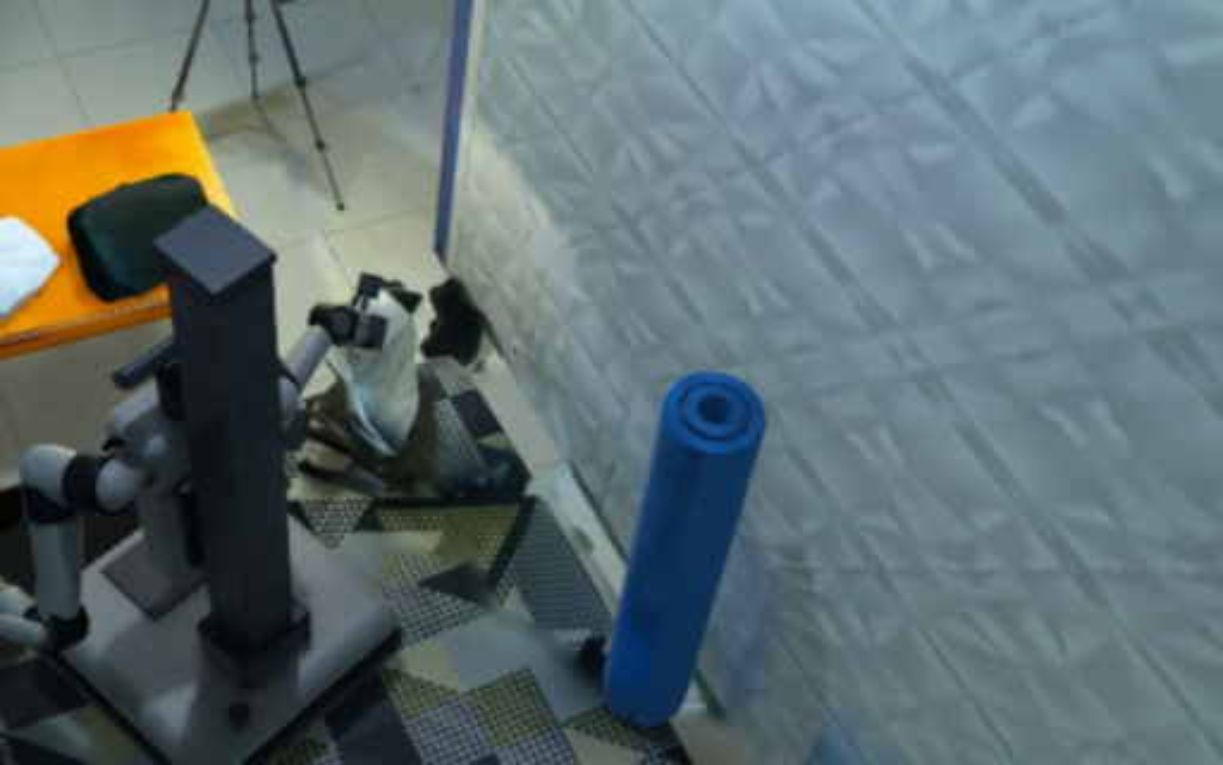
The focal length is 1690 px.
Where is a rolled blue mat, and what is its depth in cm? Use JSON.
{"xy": [679, 610], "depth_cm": 289.3}
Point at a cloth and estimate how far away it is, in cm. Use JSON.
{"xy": [321, 462], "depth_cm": 345.9}
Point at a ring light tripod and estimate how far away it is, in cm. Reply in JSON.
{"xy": [318, 142], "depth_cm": 392.2}
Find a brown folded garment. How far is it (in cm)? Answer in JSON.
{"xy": [328, 421], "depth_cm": 346.2}
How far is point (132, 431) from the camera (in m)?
2.574
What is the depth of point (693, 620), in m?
2.933
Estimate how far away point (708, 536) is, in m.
2.727
